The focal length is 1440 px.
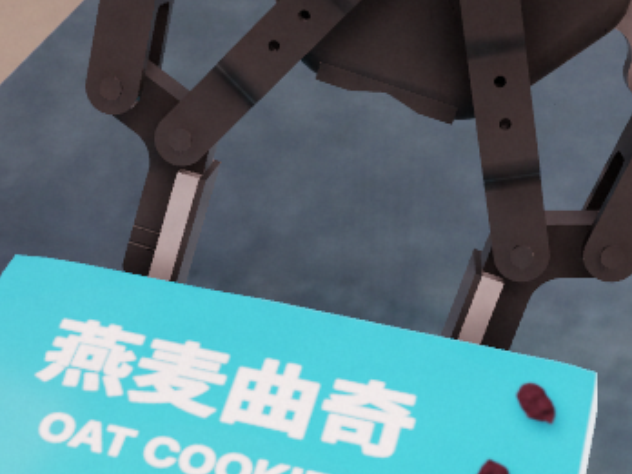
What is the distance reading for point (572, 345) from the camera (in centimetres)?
42.1

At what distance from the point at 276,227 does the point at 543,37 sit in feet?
0.537

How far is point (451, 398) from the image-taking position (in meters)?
0.298

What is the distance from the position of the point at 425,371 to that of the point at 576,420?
0.105ft

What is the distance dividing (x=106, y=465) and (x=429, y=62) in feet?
0.355

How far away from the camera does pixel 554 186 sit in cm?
46.4

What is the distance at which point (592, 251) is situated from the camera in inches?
12.41

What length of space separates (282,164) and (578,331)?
11.2cm

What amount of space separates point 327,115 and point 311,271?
7.0 centimetres

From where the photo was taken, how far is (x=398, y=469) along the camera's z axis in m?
0.287

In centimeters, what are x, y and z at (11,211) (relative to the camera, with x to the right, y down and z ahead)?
(-9.8, -0.8, 45.9)

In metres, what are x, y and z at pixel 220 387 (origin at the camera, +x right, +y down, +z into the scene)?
(-0.020, 0.031, 0.300)

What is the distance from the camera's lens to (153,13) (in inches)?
12.28

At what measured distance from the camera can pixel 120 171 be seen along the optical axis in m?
0.471

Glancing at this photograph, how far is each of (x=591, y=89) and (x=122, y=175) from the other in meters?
0.161

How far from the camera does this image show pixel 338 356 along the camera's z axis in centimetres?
30.5

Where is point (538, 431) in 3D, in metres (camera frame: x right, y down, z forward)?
(0.045, 0.039, 0.292)

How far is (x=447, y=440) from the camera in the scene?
0.954 feet
